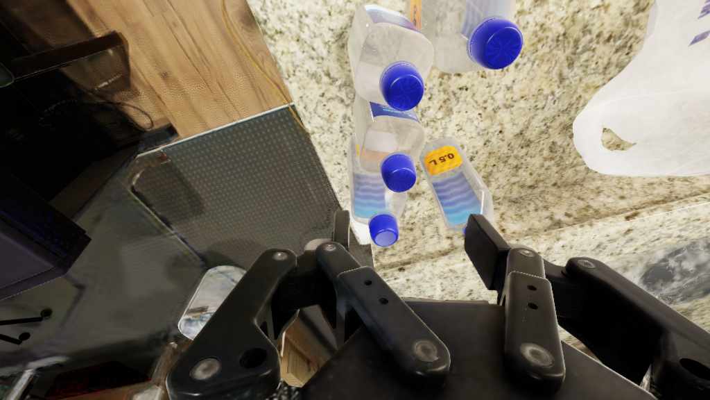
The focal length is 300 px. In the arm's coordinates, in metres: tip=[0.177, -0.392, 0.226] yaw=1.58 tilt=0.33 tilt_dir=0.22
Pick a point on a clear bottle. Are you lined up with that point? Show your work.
Clear bottle: at (459, 187)
Going straight down, the gripper lands at: (362, 69)
Error right in the picture ≈ 0.110 m
Error up in the picture ≈ -0.098 m
Picture right, in the arm's axes = (cos(yaw), sin(yaw)) = (cos(1.58), sin(1.58)) = (-0.009, 1.000)
Picture up, in the arm's axes = (-sin(yaw), cos(yaw)) = (-1.000, -0.009)
Move = error right · picture right + error up · picture up = 0.110 · (-0.009, 1.000) + (-0.098) · (-1.000, -0.009) = (0.097, 0.111) m
New position = tip + move = (0.177, -0.392) + (0.097, 0.111) = (0.274, -0.281) m
Distance to move = √(0.097² + 0.111²) = 0.147 m
Lined up (within 0.02 m)? 0.147 ≥ 0.02, so no
